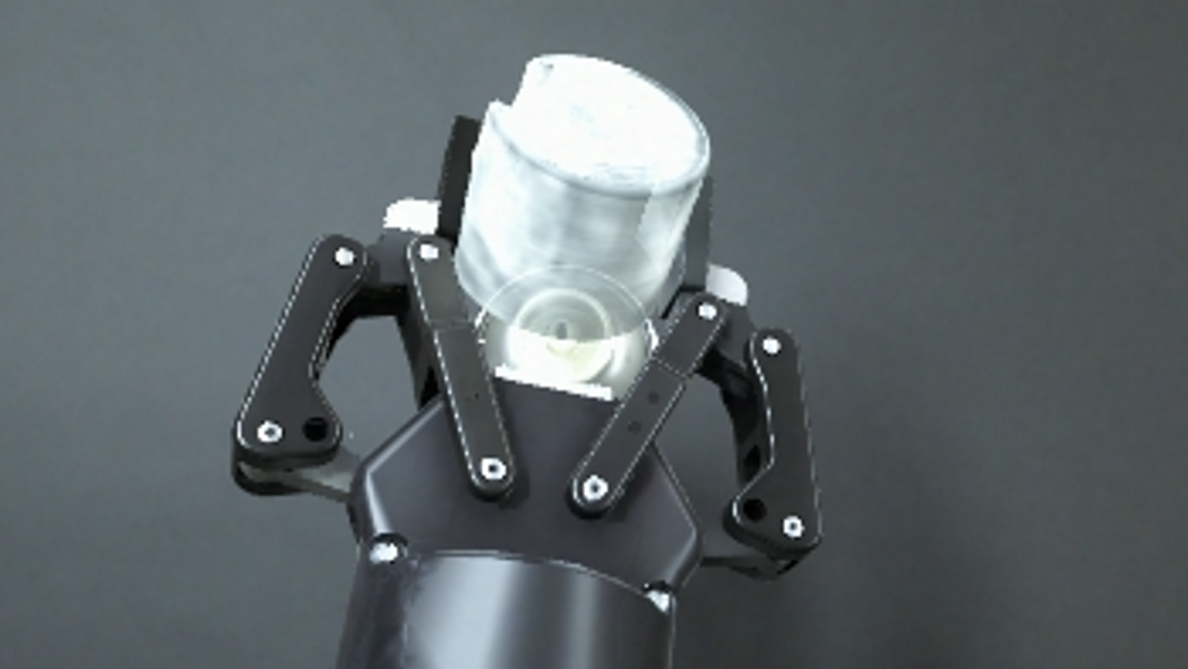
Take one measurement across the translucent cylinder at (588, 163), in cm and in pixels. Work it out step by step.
Physical size ≈ 7.4 cm
Opposite edges: (532, 332), (620, 68)
Size in the image = √((620 − 532)² + (332 − 68)²) = 278 px
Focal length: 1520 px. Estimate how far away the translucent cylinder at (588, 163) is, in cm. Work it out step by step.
Distance = focal length × physical size ÷ size in the image = 1520 × 7.4 ÷ 278 = 40.5 cm
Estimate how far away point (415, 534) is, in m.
0.340
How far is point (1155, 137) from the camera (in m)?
0.705
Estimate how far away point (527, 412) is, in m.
0.362
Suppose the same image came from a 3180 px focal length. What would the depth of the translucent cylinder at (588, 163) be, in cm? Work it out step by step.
Distance = focal length × physical size ÷ size in the image = 3180 × 7.4 ÷ 278 = 84.6 cm
